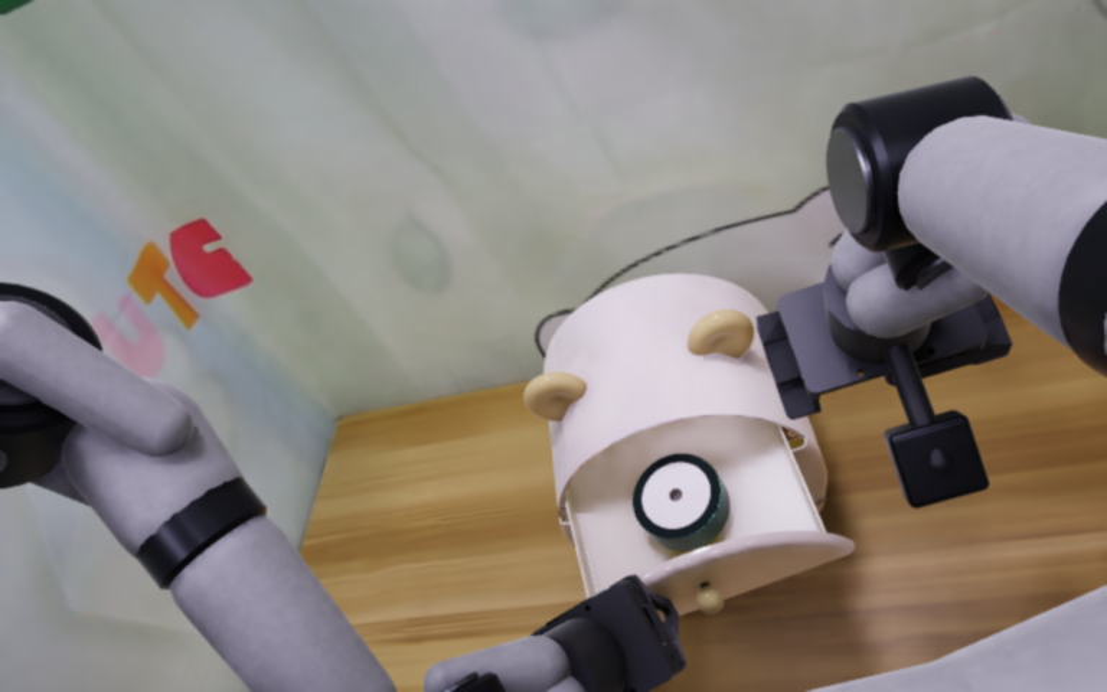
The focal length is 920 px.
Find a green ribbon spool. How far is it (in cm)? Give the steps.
Pixel: (678, 511)
Edge pixels: (647, 467), (716, 536)
Size in pixels = √((716 - 647)² + (536 - 467)²) = 98 px
Real size ≈ 7.6 cm
Distance = focal length × real size / size in pixels = 920 × 7.6 / 98 = 71.3 cm
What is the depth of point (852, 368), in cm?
52.6
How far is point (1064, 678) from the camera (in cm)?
12.9
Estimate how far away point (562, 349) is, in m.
0.829
